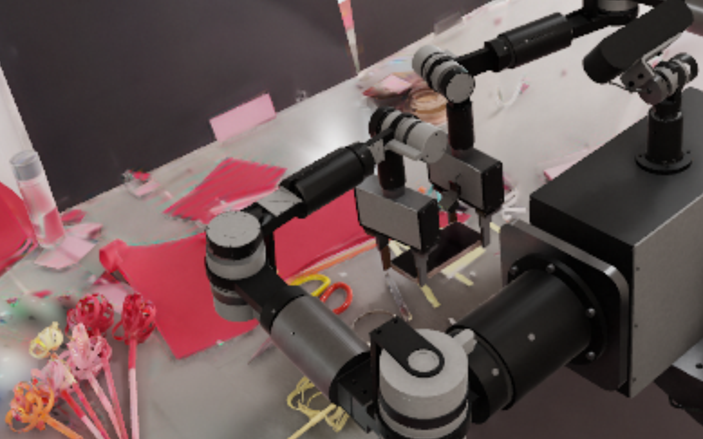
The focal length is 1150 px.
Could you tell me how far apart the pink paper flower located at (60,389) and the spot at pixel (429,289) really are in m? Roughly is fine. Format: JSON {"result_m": 0.7}
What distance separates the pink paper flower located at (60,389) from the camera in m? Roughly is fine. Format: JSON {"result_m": 1.9}
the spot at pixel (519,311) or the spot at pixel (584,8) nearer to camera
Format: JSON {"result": "spot at pixel (519,311)"}
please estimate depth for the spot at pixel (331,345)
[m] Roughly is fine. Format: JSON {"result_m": 1.4}
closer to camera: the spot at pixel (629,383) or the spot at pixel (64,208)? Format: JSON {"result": "spot at pixel (629,383)"}
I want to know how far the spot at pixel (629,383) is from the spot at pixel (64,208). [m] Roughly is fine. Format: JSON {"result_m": 1.3}
